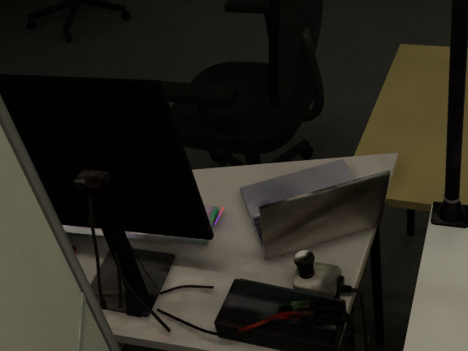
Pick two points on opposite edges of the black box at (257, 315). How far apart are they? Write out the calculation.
Actual size: about 11.6 cm
Edge pixels: (251, 344), (264, 283)
Size in the image = sqrt((264 - 251)^2 + (344 - 283)^2) = 62 px
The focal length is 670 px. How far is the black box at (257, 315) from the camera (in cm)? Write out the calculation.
Distance from the camera = focal length * actual size / size in the image = 670 * 11.6 / 62 = 125.4 cm
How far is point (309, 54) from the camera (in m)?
2.103
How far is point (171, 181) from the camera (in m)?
1.160
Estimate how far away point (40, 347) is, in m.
0.692
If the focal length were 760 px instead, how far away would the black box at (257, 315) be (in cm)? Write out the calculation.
Distance from the camera = focal length * actual size / size in the image = 760 * 11.6 / 62 = 142.2 cm
